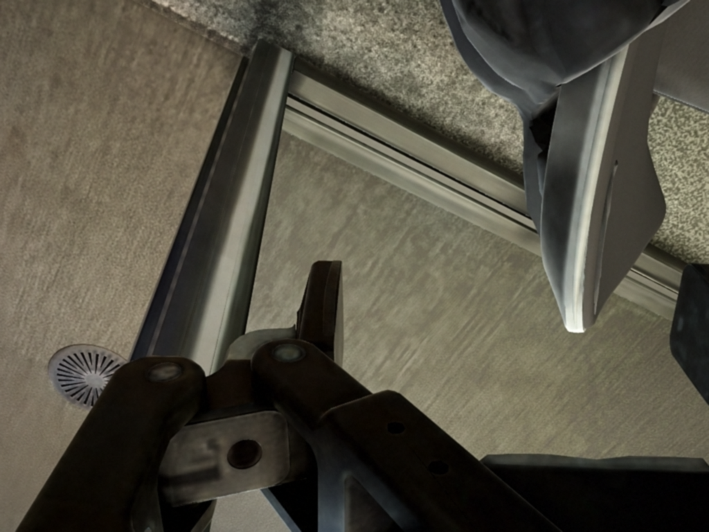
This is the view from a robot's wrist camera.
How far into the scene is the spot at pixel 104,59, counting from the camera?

1.37 metres

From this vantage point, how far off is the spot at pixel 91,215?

1.56 metres

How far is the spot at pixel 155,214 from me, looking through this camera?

1.56 metres

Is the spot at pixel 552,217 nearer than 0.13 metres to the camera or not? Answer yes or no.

no

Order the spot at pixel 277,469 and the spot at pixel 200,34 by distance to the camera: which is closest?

the spot at pixel 277,469

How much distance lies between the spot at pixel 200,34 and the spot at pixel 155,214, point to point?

0.39 metres

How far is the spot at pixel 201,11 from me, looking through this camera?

1.33 metres

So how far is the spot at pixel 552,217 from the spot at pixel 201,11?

1.22 metres

